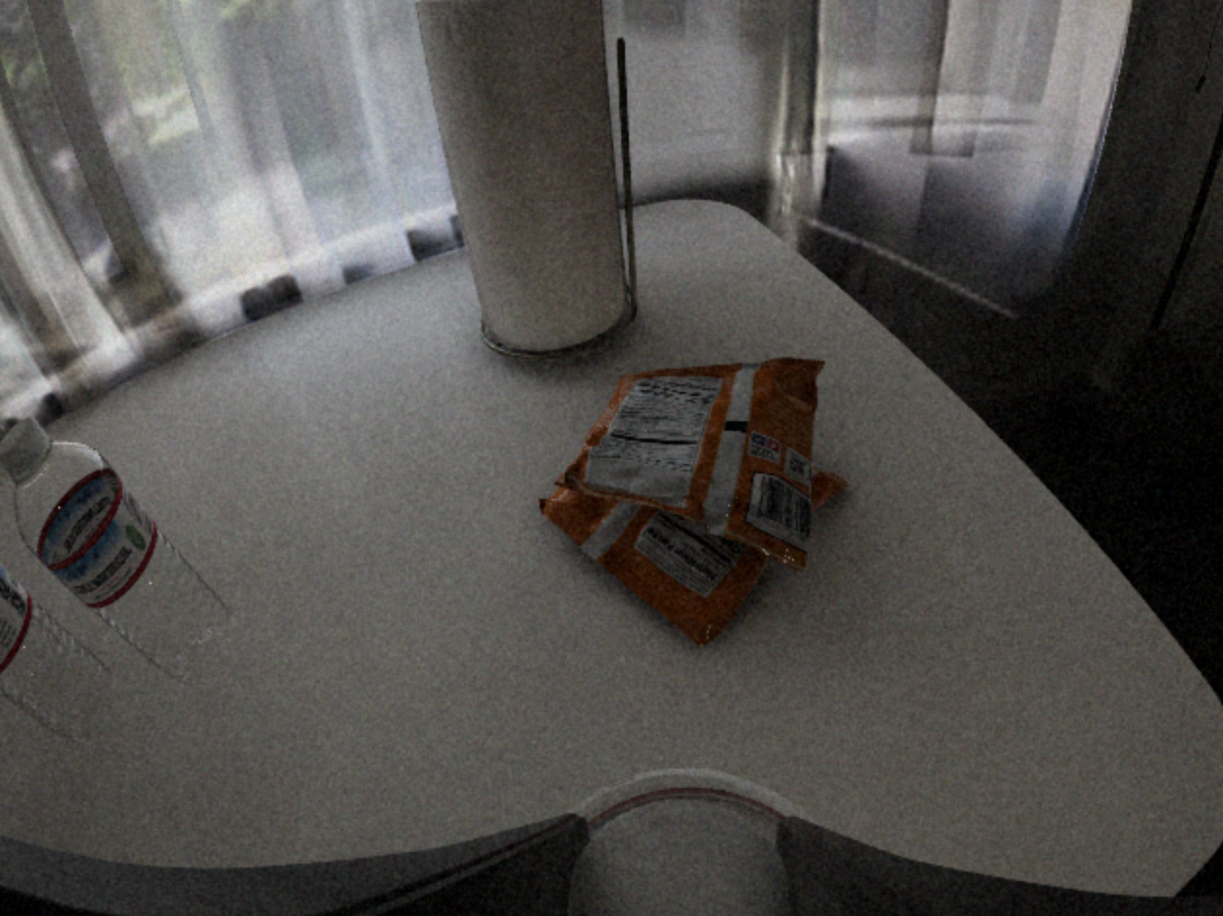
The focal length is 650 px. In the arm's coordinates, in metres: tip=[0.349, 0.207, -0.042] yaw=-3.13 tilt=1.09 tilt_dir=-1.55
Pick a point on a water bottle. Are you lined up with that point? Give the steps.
Water bottle: at (162, 616)
Where the gripper would land if it went straight down: (677, 850)
Gap right in the picture: about -0.293 m
Gap up in the picture: about 0.109 m
Picture right, in the arm's axes = (cos(yaw), sin(yaw)) = (cos(-3.13), sin(-3.13)) = (-1.000, -0.012)
Picture up, in the arm's axes = (-sin(yaw), cos(yaw)) = (0.012, -1.000)
Move = gap right * picture right + gap up * picture up = -0.293 * (-1.000, -0.012) + 0.109 * (0.012, -1.000) = (0.294, -0.105) m
Target = tip + move = (0.349, 0.207) + (0.294, -0.105) = (0.643, 0.102) m
Distance to move = sqrt(0.294^2 + (-0.105)^2) = 0.312 m
Lined up (within 0.02 m)? 0.312 >= 0.02, so no
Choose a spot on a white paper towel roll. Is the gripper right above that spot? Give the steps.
White paper towel roll: at (554, 173)
Where the gripper would land if it went straight down: (677, 850)
Gap right in the picture: about -0.098 m
Gap up in the picture: about 0.403 m
Picture right, in the arm's axes = (cos(yaw), sin(yaw)) = (cos(-3.13), sin(-3.13)) = (-1.000, -0.012)
Picture up, in the arm's axes = (-sin(yaw), cos(yaw)) = (0.012, -1.000)
Move = gap right * picture right + gap up * picture up = -0.098 * (-1.000, -0.012) + 0.403 * (0.012, -1.000) = (0.103, -0.402) m
Target = tip + move = (0.349, 0.207) + (0.103, -0.402) = (0.452, -0.195) m
Distance to move = sqrt(0.103^2 + (-0.402)^2) = 0.415 m
Lined up (within 0.02 m)? 0.415 >= 0.02, so no
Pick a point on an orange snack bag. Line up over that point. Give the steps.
Orange snack bag: at (695, 451)
Where the gripper would land if it went straight down: (677, 850)
Gap right in the picture: about -0.002 m
Gap up in the picture: about 0.224 m
Picture right, in the arm's axes = (cos(yaw), sin(yaw)) = (cos(-3.13), sin(-3.13)) = (-1.000, -0.012)
Picture up, in the arm's axes = (-sin(yaw), cos(yaw)) = (0.012, -1.000)
Move = gap right * picture right + gap up * picture up = -0.002 * (-1.000, -0.012) + 0.224 * (0.012, -1.000) = (0.005, -0.224) m
Target = tip + move = (0.349, 0.207) + (0.005, -0.224) = (0.354, -0.017) m
Distance to move = sqrt(0.005^2 + (-0.224)^2) = 0.224 m
Lined up before the move (within 0.02 m)? 0.224 >= 0.02, so no
